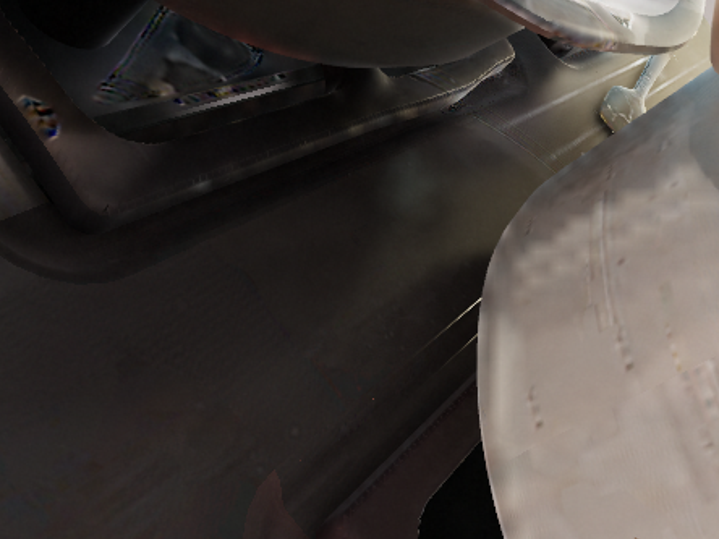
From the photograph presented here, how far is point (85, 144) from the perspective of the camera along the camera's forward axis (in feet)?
0.878

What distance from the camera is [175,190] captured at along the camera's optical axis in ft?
0.925

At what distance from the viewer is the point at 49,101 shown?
268mm

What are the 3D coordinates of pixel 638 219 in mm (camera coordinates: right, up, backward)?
(84, 15, -249)

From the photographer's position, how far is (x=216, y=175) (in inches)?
11.65

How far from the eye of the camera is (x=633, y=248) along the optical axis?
0.244 meters

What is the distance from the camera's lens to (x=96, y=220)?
0.264 m

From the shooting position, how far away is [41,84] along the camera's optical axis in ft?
0.883

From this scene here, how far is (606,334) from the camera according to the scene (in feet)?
0.782

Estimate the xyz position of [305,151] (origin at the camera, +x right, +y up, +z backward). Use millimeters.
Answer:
(-20, 46, -342)

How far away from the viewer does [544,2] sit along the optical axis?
0.217 m

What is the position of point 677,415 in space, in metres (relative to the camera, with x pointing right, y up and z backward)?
(0.082, -0.038, -0.212)
